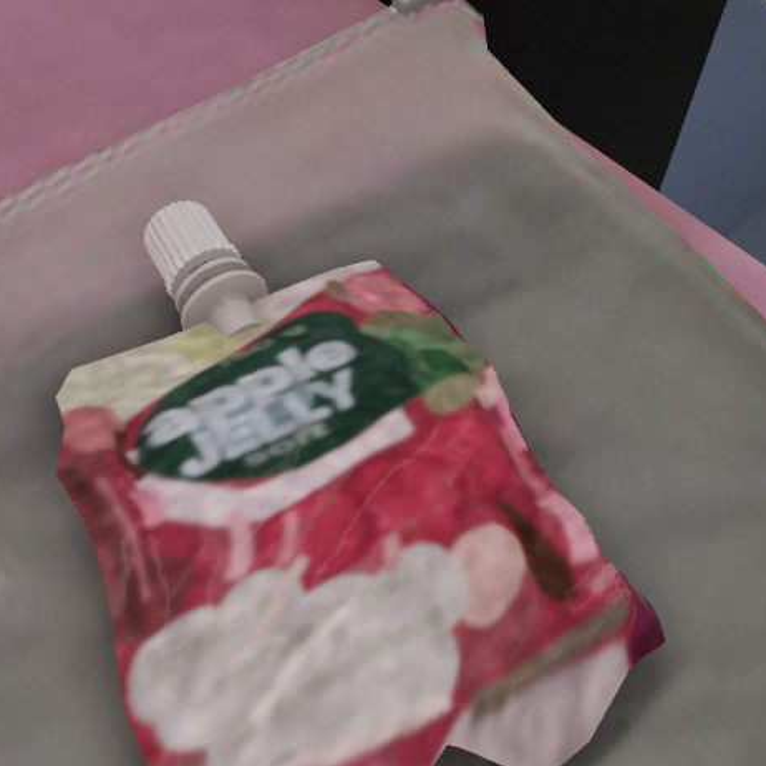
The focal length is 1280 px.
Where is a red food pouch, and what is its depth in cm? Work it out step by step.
Pixel: (387, 471)
Opposite edges: (114, 636), (532, 451)
Span in the image = √((532 - 114)² + (636 - 451)²) = 457 px
True span ≈ 8.5 cm
Depth = focal length · true span / span in the image = 1280 · 8.5 / 457 = 23.8 cm
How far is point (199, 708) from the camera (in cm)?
22.1
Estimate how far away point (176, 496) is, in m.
0.24
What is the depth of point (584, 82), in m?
0.52
